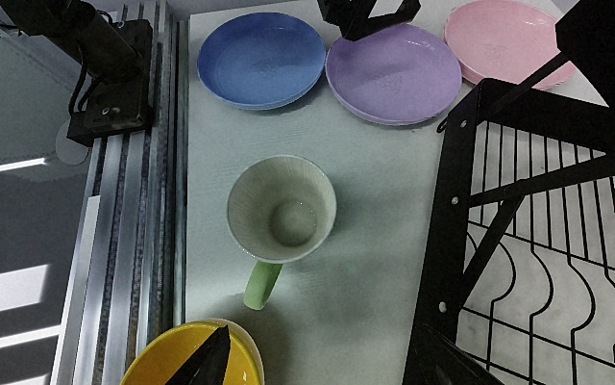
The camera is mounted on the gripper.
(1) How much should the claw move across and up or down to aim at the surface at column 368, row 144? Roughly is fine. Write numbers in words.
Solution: Eight centimetres to the right, then nine centimetres up
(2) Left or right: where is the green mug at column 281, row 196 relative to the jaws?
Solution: Left
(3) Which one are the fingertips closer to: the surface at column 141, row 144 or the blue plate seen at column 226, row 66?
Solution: The surface at column 141, row 144
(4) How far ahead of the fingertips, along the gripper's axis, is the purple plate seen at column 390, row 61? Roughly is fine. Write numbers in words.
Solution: Twenty-nine centimetres
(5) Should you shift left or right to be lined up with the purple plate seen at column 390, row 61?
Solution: Right
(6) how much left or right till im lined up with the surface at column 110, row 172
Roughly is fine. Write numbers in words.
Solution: Twenty-seven centimetres to the left
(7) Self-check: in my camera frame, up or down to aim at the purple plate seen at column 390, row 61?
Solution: Up
